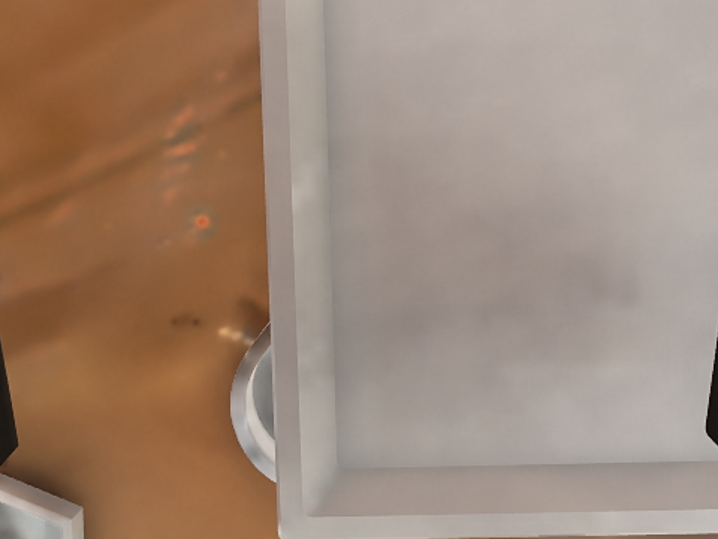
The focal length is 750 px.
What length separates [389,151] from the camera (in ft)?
0.406

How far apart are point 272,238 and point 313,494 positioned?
4.2cm

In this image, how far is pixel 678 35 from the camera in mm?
123

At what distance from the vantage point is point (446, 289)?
12.5cm

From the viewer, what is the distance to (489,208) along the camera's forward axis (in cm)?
12.4

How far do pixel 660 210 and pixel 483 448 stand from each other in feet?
0.161

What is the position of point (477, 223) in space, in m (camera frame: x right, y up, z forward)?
(0.020, 0.007, 0.124)

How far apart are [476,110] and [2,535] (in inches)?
6.62

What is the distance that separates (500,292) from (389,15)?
49 millimetres

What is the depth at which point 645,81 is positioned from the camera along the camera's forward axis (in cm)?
12.3

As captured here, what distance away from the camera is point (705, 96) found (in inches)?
4.85

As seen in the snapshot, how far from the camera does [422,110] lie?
12.4cm

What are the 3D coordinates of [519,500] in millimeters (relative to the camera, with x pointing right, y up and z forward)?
(26, -38, 120)

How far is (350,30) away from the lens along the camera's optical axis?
123 mm

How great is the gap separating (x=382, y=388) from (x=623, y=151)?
0.055 metres

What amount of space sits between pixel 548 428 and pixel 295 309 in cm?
4.8

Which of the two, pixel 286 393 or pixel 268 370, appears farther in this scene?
pixel 268 370

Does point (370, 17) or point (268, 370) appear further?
point (268, 370)

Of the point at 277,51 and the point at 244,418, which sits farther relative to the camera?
the point at 244,418

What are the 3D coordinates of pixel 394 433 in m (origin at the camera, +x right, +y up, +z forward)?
(0.006, -0.028, 0.126)

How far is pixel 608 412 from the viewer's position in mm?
126
